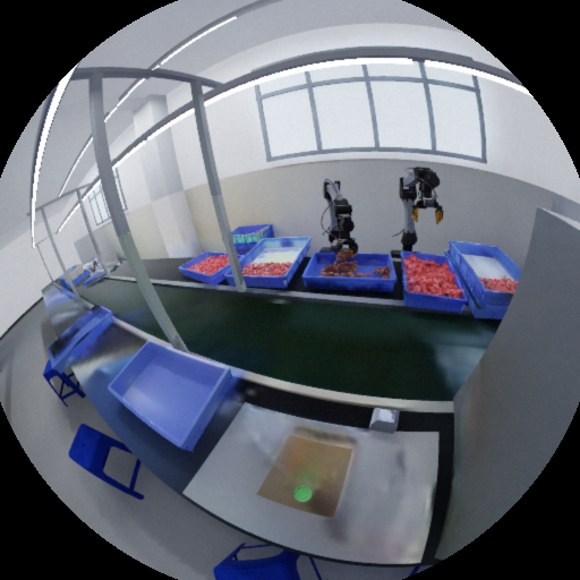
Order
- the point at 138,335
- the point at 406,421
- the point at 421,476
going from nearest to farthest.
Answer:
the point at 421,476 < the point at 406,421 < the point at 138,335

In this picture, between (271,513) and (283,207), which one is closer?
(271,513)

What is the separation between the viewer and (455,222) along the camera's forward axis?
1772mm

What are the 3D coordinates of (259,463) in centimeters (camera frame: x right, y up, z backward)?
(-7.2, -41.9, -39.4)

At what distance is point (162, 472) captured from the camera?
353 millimetres

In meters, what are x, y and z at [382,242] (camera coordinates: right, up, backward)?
(1.059, 0.539, -2.263)

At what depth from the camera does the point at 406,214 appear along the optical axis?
3.456 ft

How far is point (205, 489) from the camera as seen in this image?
0.328 metres

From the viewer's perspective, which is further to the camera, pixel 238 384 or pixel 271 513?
pixel 238 384

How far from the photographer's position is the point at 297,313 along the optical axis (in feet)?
3.006

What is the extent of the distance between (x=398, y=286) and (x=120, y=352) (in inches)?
54.39

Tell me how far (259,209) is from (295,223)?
49.8 centimetres

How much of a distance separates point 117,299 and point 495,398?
211.2 cm

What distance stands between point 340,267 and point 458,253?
64.6cm

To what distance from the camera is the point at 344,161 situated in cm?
191.1

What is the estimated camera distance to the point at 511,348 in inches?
8.82

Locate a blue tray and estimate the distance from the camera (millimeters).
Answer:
[482, 255], 913 millimeters

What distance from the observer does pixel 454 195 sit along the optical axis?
1.628m
